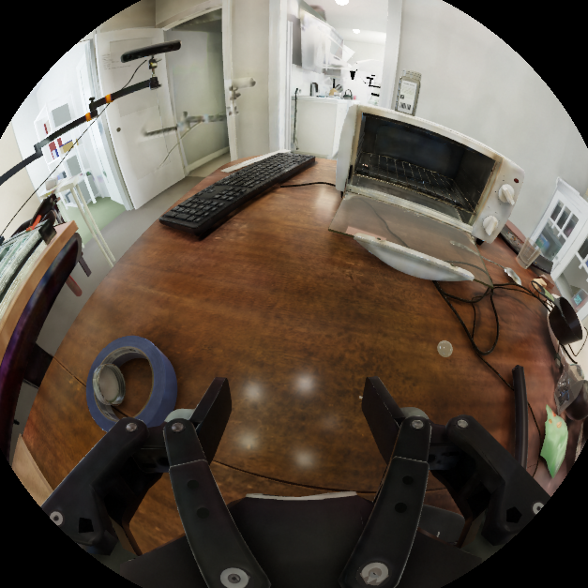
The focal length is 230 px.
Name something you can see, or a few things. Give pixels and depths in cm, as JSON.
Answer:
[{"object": "silver jar lid", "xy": [107, 393], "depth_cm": 16.2}, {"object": "shaker", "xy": [411, 81], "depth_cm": 25.7}, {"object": "black cord", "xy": [474, 346], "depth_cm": 22.2}, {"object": "black keyboard", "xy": [243, 188], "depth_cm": 42.5}]

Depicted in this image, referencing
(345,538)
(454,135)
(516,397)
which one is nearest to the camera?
(345,538)

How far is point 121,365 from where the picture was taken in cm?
20.0

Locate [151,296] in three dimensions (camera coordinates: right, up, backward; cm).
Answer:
(-19.4, -0.4, -26.8)

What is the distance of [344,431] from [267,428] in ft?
0.229

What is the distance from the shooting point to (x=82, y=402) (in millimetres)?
164

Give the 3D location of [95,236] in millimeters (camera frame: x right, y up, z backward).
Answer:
(-1351, 389, -1094)

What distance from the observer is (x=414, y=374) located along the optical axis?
211mm

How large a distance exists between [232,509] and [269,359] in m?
0.185

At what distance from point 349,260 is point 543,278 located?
51.0 centimetres

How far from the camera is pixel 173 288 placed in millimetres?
278

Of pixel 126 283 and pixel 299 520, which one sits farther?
pixel 126 283

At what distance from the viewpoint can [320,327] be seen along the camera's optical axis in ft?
0.814

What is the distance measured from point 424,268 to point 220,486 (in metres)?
0.353

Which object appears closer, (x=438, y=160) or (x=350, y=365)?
(x=350, y=365)

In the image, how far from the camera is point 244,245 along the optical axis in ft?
1.099

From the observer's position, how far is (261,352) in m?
0.227

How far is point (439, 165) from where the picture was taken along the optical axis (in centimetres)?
44.3
